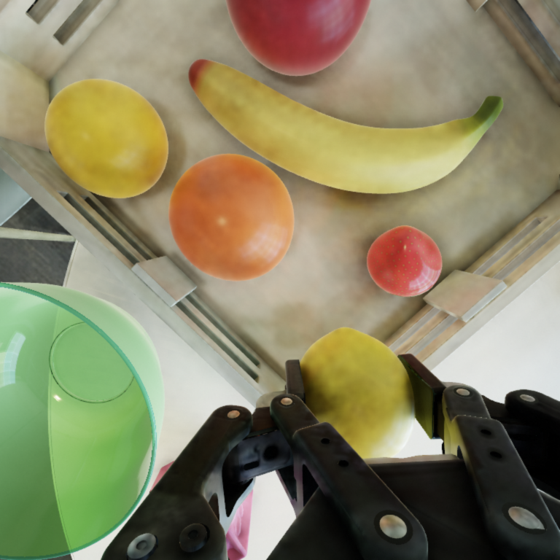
What's the depth of the red strawberry seen at (410, 267) in this frame?
The depth is 18.9 cm.
What's the depth of the surface at (76, 253) in this frame?
The depth is 23.3 cm.
What's the depth of the yellow fruit seen at (100, 118) in this frame?
The depth is 16.1 cm.
What's the depth of the orange fruit seen at (233, 205) in this frame?
The depth is 15.5 cm.
What's the depth of the yellow banana seen at (310, 145) in this frame?
The depth is 18.2 cm.
What's the depth of the surface at (150, 511) in this frame?
The depth is 7.3 cm.
